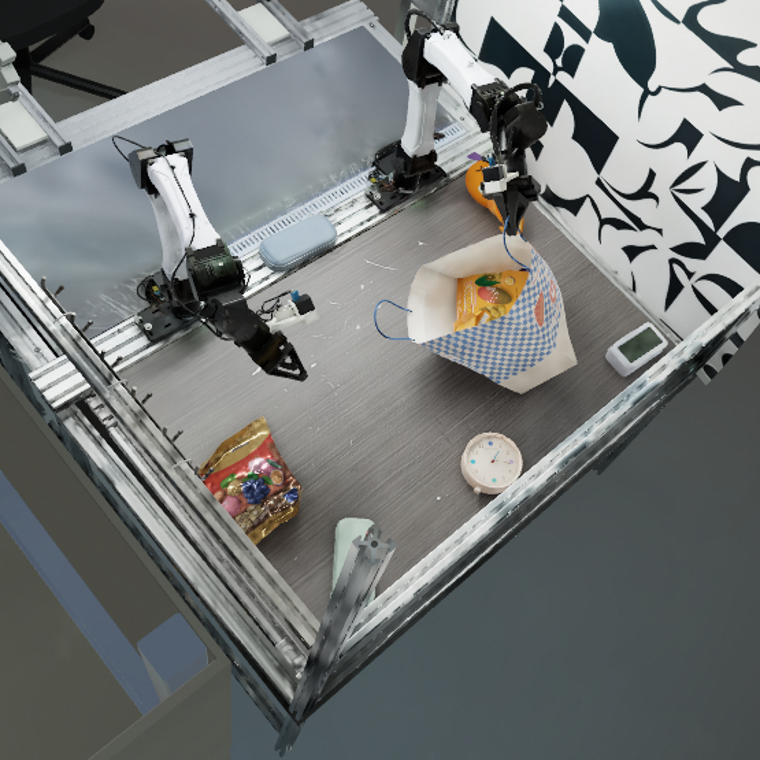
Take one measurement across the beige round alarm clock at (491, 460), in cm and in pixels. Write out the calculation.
Actual size ≈ 13.0 cm
Edge pixels: (491, 433), (491, 494)
Size in the image = 494 − 433 = 61 px
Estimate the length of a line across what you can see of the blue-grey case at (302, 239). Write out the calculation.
Actual size ≈ 17.8 cm
Edge pixels: (261, 260), (332, 224)
Size in the image = √((332 − 261)² + (260 − 224)²) = 80 px
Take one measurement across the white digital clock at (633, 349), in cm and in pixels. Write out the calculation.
Actual size ≈ 13.9 cm
Edge pixels: (612, 365), (659, 332)
Size in the image = √((659 − 612)² + (365 − 332)²) = 57 px
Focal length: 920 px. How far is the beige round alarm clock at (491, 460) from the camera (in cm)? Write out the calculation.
Distance = focal length × actual size / size in the image = 920 × 13.0 / 61 = 196.1 cm
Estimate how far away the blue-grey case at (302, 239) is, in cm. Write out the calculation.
Distance = focal length × actual size / size in the image = 920 × 17.8 / 80 = 204.7 cm
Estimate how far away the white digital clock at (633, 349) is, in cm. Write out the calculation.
Distance = focal length × actual size / size in the image = 920 × 13.9 / 57 = 224.4 cm
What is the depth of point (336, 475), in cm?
183.4
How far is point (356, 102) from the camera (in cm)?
230.7
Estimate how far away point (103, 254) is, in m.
1.937
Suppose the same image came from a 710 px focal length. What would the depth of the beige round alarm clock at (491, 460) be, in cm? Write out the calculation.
Distance = focal length × actual size / size in the image = 710 × 13.0 / 61 = 151.3 cm
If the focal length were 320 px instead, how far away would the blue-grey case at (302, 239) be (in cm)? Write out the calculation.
Distance = focal length × actual size / size in the image = 320 × 17.8 / 80 = 71.2 cm
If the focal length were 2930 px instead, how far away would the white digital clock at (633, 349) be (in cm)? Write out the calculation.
Distance = focal length × actual size / size in the image = 2930 × 13.9 / 57 = 714.5 cm
